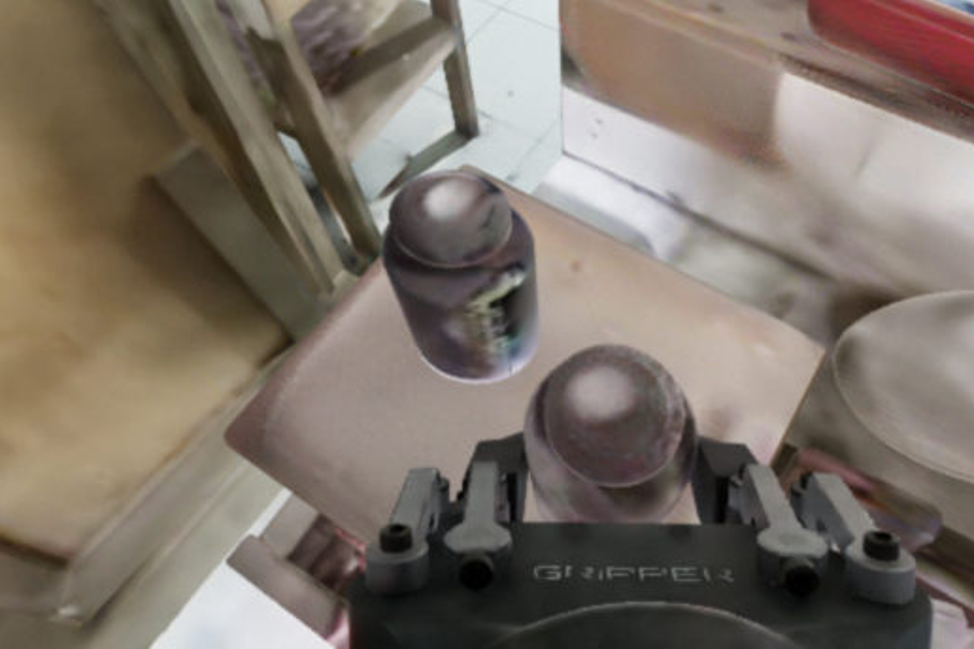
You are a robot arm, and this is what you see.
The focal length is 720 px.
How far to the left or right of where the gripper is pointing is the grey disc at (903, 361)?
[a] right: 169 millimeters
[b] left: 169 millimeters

a

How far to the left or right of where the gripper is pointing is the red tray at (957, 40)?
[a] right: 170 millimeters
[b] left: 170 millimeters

a

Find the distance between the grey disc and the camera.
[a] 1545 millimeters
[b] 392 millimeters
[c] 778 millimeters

b

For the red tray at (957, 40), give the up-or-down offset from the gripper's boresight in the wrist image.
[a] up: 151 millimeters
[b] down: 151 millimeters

a

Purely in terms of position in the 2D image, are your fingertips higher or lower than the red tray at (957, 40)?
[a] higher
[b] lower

b

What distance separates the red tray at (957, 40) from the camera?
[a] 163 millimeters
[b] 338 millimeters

b

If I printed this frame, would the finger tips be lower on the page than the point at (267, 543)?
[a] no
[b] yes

a

